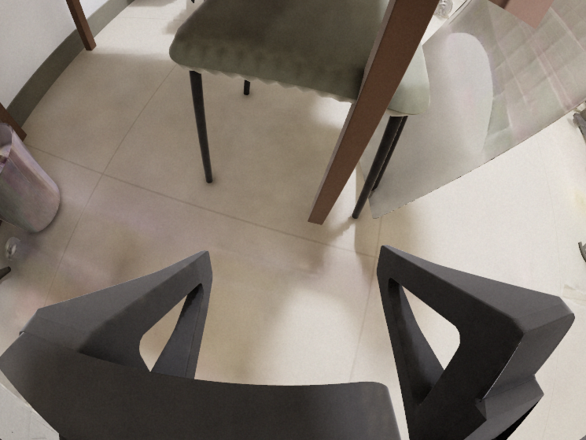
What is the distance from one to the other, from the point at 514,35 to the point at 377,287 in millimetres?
625

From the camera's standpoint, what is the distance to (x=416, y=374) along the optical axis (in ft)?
0.269

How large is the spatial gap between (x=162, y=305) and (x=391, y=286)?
0.260 ft

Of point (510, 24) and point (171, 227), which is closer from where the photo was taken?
point (510, 24)

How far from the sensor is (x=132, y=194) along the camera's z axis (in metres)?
0.709

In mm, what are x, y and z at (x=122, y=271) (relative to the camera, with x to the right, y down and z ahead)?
(-423, 140, 635)

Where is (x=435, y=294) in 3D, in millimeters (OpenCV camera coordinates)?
(38, 21, 70)

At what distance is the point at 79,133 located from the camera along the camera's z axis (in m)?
0.757

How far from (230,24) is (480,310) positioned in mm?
434

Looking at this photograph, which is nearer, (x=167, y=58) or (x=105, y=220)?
(x=105, y=220)

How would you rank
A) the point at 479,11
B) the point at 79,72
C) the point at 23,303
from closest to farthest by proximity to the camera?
the point at 479,11 < the point at 23,303 < the point at 79,72

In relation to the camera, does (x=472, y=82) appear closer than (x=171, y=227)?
Yes

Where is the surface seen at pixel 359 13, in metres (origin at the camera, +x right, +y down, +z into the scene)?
(0.114, -0.339, 0.389)

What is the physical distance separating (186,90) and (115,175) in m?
0.374

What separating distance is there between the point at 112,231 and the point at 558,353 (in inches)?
58.05

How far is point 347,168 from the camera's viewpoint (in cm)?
48.1

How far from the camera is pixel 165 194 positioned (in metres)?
0.721

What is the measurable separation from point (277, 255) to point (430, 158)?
410 mm

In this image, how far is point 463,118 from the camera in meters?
0.434

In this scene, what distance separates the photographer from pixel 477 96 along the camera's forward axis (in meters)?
0.406

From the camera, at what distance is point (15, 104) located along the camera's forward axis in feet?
2.185

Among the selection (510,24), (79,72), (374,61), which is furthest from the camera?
(79,72)

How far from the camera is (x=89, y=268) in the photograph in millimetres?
622
